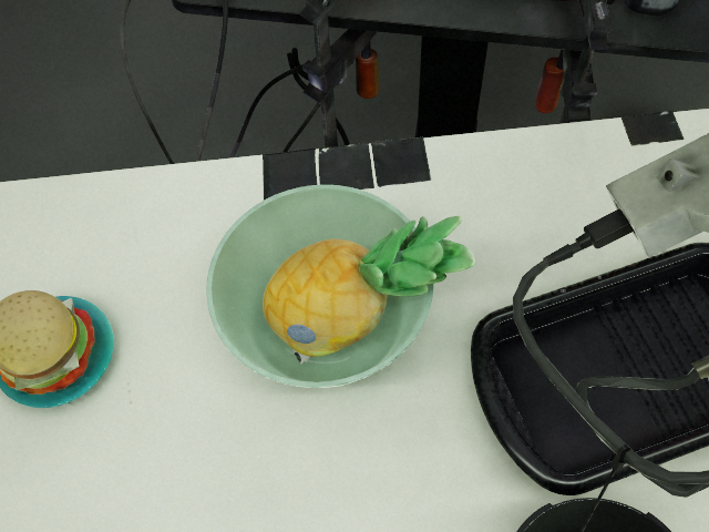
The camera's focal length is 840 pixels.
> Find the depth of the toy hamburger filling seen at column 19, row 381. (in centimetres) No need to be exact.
around 65 cm
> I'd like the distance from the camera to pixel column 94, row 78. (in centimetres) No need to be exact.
around 187 cm
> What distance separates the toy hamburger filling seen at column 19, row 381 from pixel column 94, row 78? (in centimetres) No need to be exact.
around 136 cm
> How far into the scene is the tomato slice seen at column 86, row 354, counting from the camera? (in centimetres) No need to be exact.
around 67 cm
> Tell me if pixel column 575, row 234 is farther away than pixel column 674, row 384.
yes
